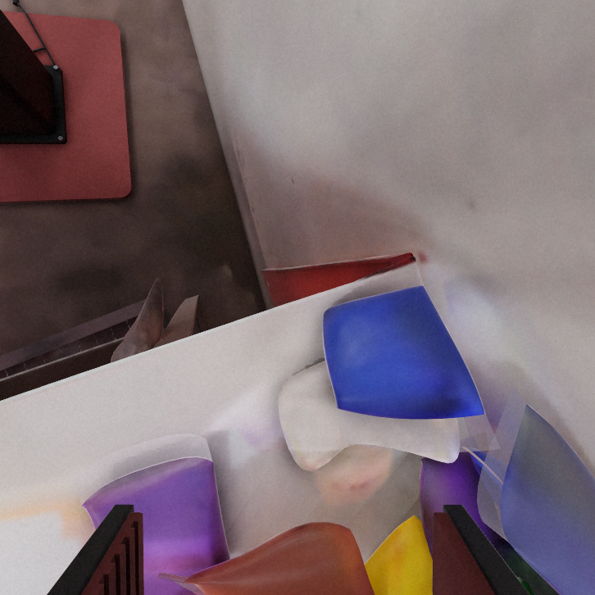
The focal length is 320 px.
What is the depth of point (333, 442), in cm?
13.8
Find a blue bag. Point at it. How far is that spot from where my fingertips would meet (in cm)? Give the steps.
Where the fingertips would meet: at (288, 528), depth ≈ 8.6 cm
Blue bag: at (387, 398), depth ≈ 12.6 cm
Ahead = object depth - fingertip depth = 12.6 - 8.6 = 4.0 cm
Right of the fingertips ≈ 3.8 cm
Down from the fingertips ≈ -1.7 cm
Total distance = √(ahead² + right² + down²) = √(4.0² + 3.8² + (-1.7)²) = 5.8 cm
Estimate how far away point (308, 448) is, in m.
0.14
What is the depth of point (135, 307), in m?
0.74
